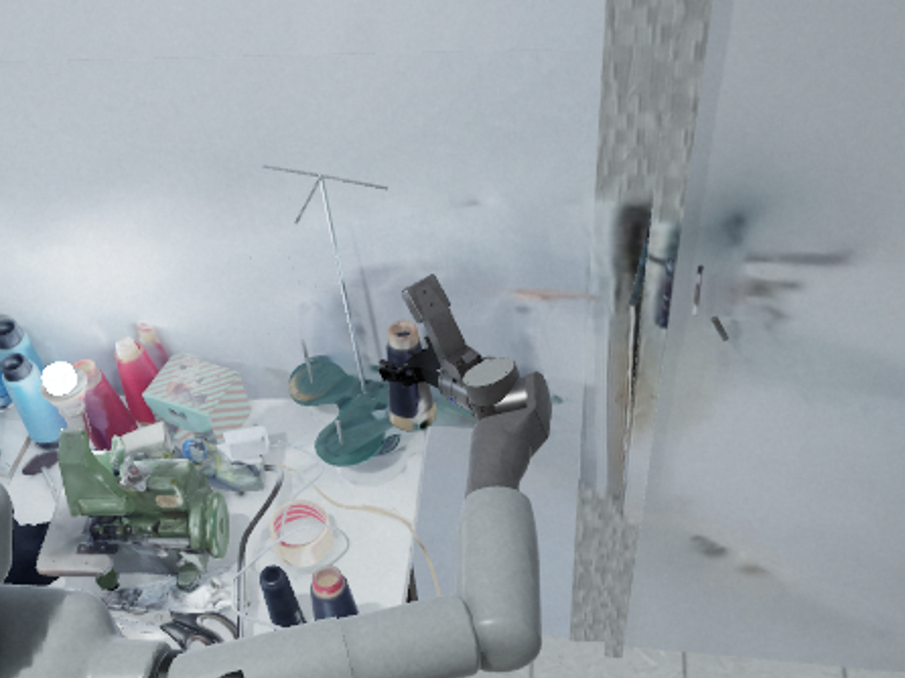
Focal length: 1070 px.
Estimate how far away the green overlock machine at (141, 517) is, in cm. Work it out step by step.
True size ≈ 26.5 cm
Edges: (56, 503), (228, 533)
Size in pixels = sqrt((228 - 56)^2 + (533 - 503)^2) = 175 px
Depth = focal length * true size / size in pixels = 1070 * 26.5 / 175 = 162.0 cm
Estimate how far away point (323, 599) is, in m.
1.375
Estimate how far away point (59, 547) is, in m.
1.534
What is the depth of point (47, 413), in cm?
176.1
